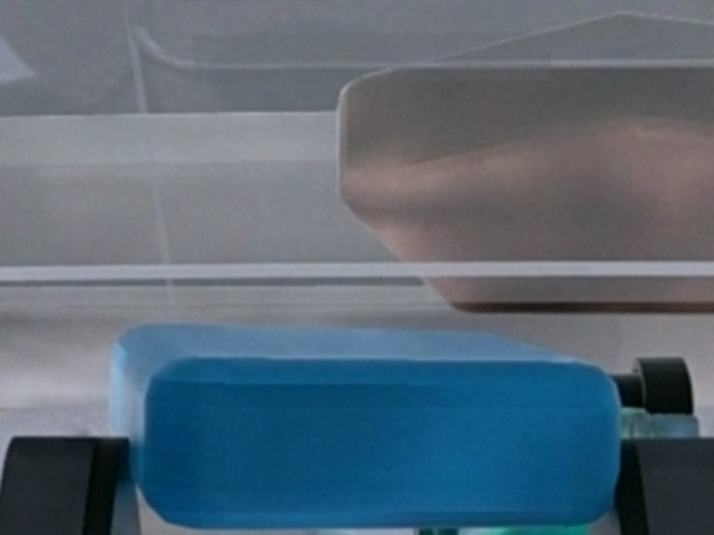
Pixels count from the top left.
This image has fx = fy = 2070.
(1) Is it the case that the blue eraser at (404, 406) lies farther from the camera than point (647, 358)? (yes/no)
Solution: no
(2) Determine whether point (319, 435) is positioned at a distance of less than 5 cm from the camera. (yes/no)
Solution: no
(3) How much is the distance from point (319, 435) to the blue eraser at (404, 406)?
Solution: 0.5 cm
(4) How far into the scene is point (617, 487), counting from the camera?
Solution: 11.8 cm
